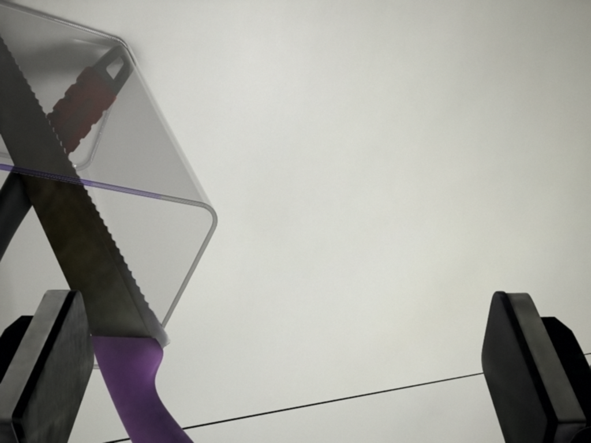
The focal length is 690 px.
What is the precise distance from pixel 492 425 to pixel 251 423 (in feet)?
1.285

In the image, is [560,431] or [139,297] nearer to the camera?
[560,431]

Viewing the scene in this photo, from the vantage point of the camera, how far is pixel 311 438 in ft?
2.598

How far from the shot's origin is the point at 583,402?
121 mm

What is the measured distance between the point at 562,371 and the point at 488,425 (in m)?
0.886

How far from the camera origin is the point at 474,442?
3.161 feet

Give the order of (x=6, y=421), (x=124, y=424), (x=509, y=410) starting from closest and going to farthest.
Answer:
(x=6, y=421)
(x=509, y=410)
(x=124, y=424)

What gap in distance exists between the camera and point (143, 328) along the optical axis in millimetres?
332

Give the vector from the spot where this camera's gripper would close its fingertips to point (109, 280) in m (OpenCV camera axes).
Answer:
(-0.088, 0.013, 0.177)

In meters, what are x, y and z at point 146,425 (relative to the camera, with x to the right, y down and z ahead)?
(-0.069, 0.094, 0.319)

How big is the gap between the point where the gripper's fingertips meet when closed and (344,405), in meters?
0.642

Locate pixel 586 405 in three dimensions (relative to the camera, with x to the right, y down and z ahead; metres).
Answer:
(0.050, 0.032, 0.120)

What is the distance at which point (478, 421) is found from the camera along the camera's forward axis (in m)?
0.924

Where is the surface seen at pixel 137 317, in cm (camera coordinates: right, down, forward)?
(-7.6, 4.6, 33.3)

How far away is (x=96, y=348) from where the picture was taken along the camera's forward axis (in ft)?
1.095

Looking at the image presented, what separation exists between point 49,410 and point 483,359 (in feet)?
0.294

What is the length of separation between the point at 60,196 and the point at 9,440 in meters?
0.245

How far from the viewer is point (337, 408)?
771 millimetres

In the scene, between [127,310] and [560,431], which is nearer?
[560,431]

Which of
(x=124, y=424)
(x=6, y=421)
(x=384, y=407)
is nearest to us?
(x=6, y=421)

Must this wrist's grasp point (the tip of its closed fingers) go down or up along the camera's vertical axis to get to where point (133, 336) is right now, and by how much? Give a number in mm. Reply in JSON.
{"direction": "down", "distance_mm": 39}

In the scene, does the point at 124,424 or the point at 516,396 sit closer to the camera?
the point at 516,396

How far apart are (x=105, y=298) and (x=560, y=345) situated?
248mm

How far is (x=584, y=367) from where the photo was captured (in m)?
0.128

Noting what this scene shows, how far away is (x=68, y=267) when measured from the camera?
34.1 cm

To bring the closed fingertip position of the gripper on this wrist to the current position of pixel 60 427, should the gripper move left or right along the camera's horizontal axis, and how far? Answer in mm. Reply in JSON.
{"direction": "left", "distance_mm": 42}
